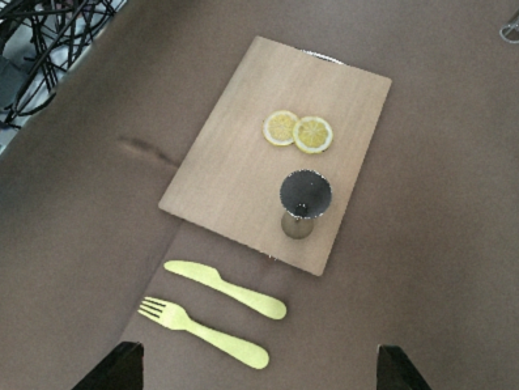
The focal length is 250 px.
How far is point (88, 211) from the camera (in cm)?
35.9
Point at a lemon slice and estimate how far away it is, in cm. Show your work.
Location: (277, 127)
Edges: (262, 124), (292, 130)
Span in the image = √((292 − 262)² + (130 − 124)²) = 31 px
Real span ≈ 4.5 cm
Distance = focal length × real span ÷ span in the image = 250 × 4.5 ÷ 31 = 36.3 cm
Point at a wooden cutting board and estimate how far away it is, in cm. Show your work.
Location: (239, 172)
Edges: (209, 116), (356, 178)
Span in the image = √((356 − 209)² + (178 − 116)²) = 160 px
Real span ≈ 23.8 cm
Distance = focal length × real span ÷ span in the image = 250 × 23.8 ÷ 160 = 37.2 cm
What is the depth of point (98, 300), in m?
0.326
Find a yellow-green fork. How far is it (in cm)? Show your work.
Location: (179, 318)
Edges: (142, 301), (267, 363)
Span in the image = √((267 − 142)² + (363 − 301)²) = 140 px
Real span ≈ 16.9 cm
Distance = focal length × real span ÷ span in the image = 250 × 16.9 ÷ 140 = 30.2 cm
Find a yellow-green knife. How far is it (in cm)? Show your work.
Location: (234, 291)
Edges: (172, 260), (286, 313)
Span in the image = √((286 − 172)² + (313 − 260)²) = 126 px
Real span ≈ 16.2 cm
Distance = focal length × real span ÷ span in the image = 250 × 16.2 ÷ 126 = 32.1 cm
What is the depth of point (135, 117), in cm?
40.3
